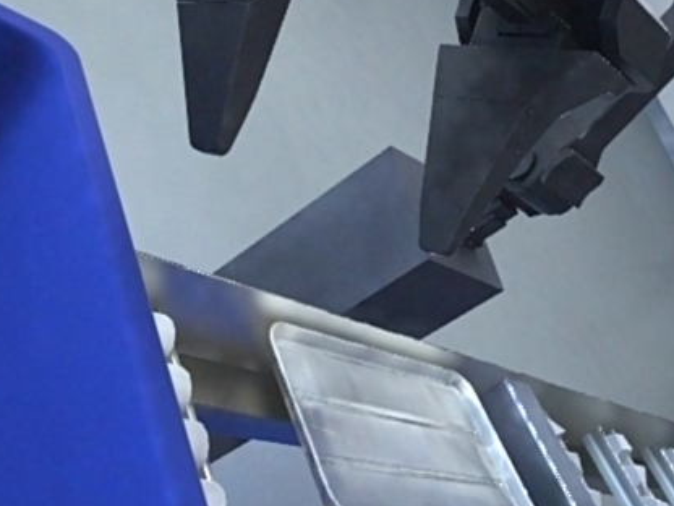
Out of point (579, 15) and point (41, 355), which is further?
point (579, 15)

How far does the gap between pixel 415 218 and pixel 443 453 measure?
0.935 ft

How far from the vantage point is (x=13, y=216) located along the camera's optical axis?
0.311m

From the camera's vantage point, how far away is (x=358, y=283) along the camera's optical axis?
3.152 feet

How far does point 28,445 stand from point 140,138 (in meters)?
1.789

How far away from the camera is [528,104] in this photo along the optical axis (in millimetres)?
278

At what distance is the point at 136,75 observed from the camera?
2.111 meters

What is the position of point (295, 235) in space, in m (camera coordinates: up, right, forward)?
(0.019, -0.045, 1.038)

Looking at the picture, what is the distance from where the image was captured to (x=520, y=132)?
0.918 ft

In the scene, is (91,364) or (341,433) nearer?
(91,364)

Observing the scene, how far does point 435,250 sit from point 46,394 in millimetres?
118

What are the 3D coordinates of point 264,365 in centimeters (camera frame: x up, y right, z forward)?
(-8.1, -5.2, 69.8)

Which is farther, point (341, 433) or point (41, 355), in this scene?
point (341, 433)

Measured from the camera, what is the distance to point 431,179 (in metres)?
0.290

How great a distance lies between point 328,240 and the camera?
1.004 metres

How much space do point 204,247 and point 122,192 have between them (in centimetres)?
21.4

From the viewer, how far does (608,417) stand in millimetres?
1027
